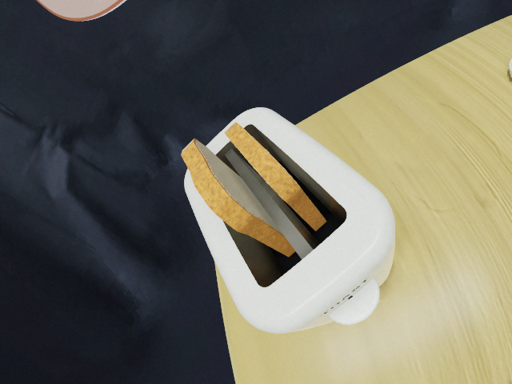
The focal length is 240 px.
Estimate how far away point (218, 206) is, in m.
0.140
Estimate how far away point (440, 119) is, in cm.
27.4
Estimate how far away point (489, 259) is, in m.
0.170
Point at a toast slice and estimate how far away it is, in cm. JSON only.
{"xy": [278, 178], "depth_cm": 15.0}
